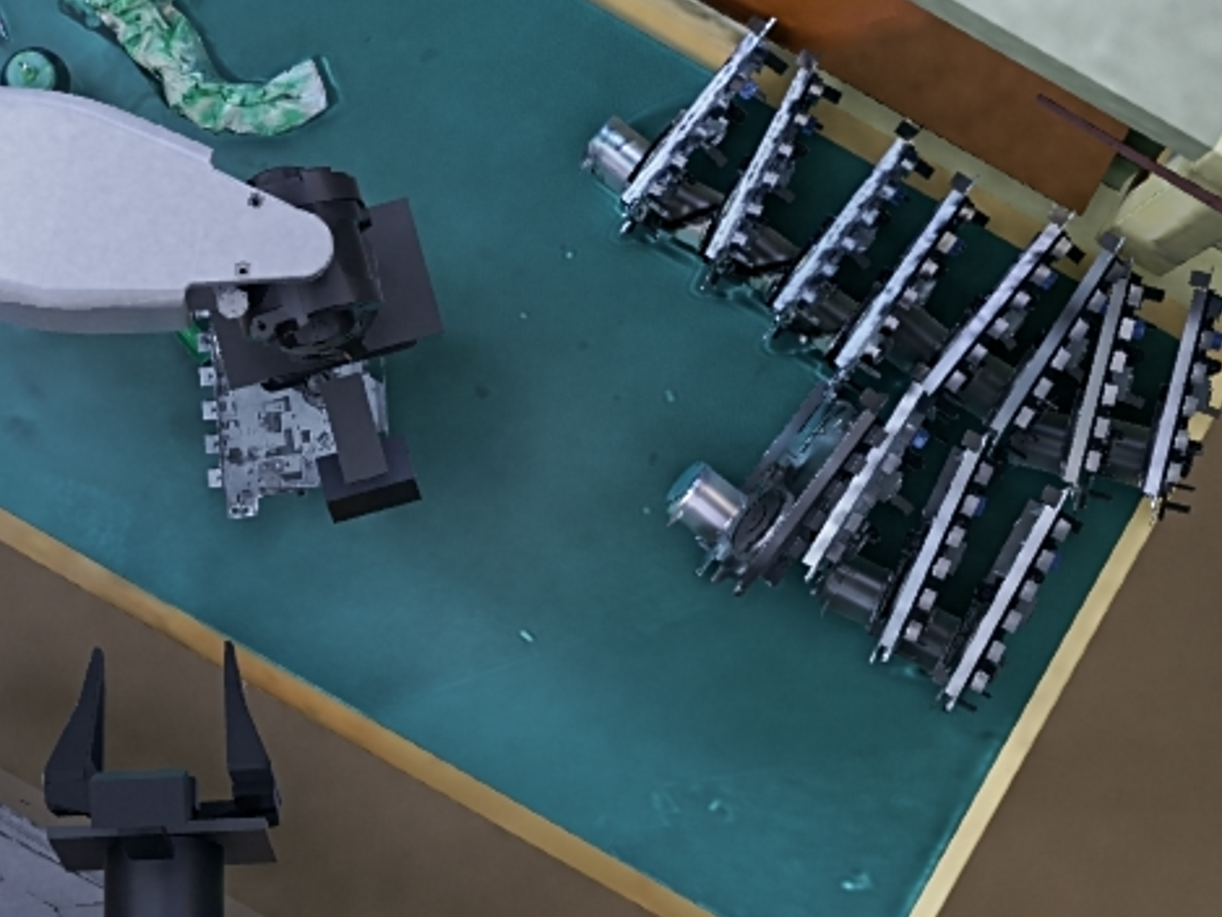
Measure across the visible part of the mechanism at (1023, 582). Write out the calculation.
Actual size ≈ 11.4 cm
Edge pixels: (933, 682), (1079, 521)
Size in pixels = √((1079 − 933)² + (682 − 521)²) = 217 px
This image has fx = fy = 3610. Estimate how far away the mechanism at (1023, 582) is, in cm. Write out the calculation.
Distance = focal length × actual size ÷ size in pixels = 3610 × 11.4 ÷ 217 = 189.6 cm
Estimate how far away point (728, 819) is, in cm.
183.4
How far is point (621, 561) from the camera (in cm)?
184.1
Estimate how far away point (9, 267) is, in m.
1.492
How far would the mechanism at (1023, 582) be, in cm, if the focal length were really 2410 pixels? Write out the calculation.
Distance = focal length × actual size ÷ size in pixels = 2410 × 11.4 ÷ 217 = 126.6 cm
